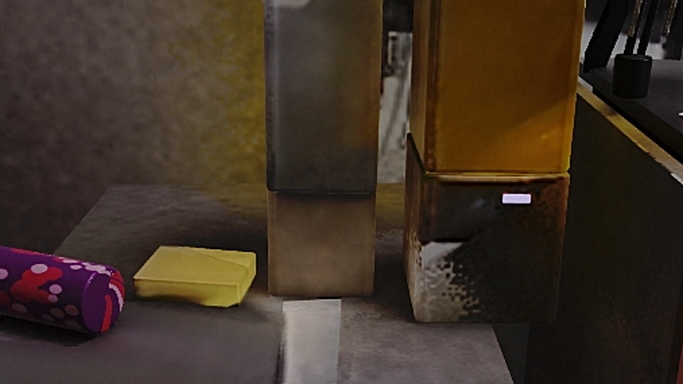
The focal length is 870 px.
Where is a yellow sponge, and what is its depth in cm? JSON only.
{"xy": [178, 270], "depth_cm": 90.1}
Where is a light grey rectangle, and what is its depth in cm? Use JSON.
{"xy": [301, 364], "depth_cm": 76.5}
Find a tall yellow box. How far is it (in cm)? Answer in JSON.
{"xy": [469, 112], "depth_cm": 79.0}
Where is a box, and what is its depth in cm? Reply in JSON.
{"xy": [456, 220], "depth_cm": 82.1}
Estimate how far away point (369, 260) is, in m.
0.898
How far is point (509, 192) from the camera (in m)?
0.815
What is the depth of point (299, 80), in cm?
81.6
